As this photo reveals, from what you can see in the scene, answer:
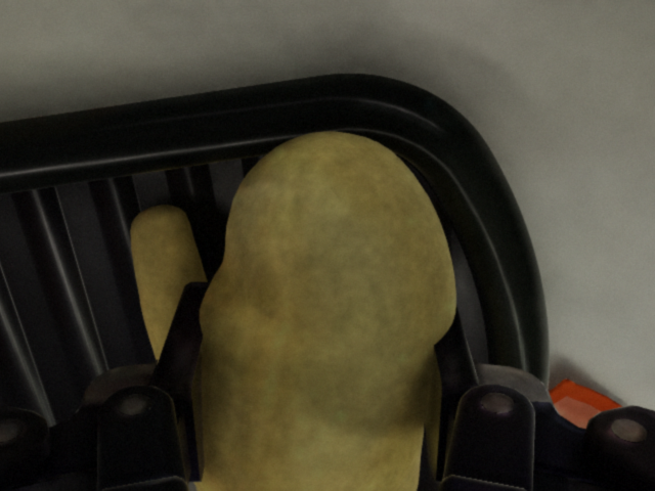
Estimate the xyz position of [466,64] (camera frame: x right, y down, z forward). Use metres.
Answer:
(0.031, -0.041, 0.171)

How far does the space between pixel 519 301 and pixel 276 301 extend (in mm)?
62

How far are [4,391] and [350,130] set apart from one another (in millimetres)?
118

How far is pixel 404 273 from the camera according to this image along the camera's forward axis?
0.129 m

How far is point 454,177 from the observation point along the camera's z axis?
148 mm

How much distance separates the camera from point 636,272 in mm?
203

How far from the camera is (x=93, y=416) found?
0.405 feet

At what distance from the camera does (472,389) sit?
12.1cm

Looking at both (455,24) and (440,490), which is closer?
(440,490)

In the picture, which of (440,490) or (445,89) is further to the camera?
(445,89)

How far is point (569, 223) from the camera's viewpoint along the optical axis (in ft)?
0.636

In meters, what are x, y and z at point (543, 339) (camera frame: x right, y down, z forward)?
(0.049, 0.021, 0.173)

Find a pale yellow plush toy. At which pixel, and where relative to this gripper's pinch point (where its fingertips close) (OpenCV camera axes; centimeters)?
(309, 293), offset (-0.1, -0.7, -4.0)

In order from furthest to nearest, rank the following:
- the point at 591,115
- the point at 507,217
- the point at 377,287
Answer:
the point at 591,115 > the point at 507,217 > the point at 377,287

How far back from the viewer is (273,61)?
16.6 centimetres

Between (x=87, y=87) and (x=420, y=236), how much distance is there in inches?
3.24

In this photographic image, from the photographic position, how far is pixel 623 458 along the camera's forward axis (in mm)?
108
